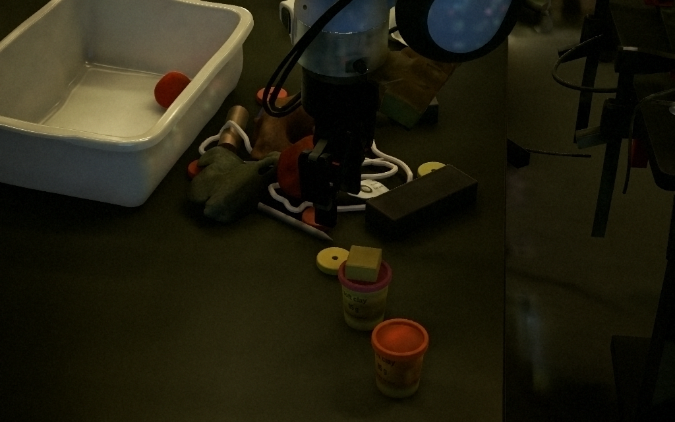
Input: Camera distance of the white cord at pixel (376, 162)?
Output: 1.39 m
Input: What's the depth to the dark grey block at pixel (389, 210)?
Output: 1.28 m
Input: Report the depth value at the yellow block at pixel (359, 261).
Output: 1.12 m
